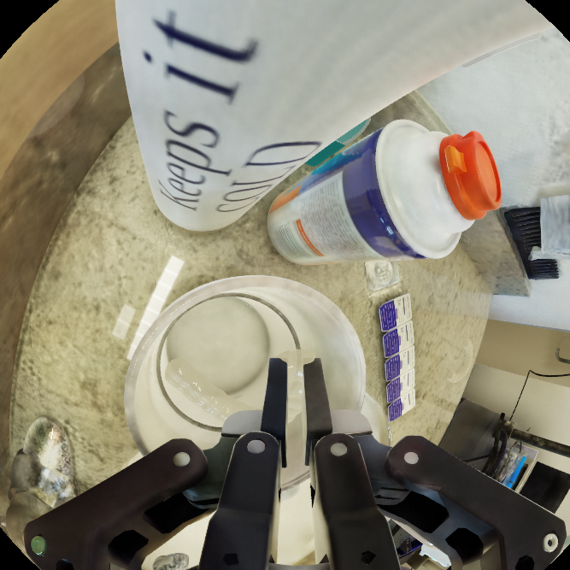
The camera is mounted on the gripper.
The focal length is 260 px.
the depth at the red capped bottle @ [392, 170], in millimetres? I'd say 84 millimetres.
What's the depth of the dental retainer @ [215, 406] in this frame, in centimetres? Close to 11 centimetres.
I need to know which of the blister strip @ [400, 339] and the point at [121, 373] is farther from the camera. Farther: the blister strip @ [400, 339]
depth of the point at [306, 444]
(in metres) About 0.07 metres from the camera.
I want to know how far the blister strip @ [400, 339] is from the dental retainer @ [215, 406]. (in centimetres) ~20 centimetres
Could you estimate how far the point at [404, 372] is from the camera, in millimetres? I'd say 251 millimetres.
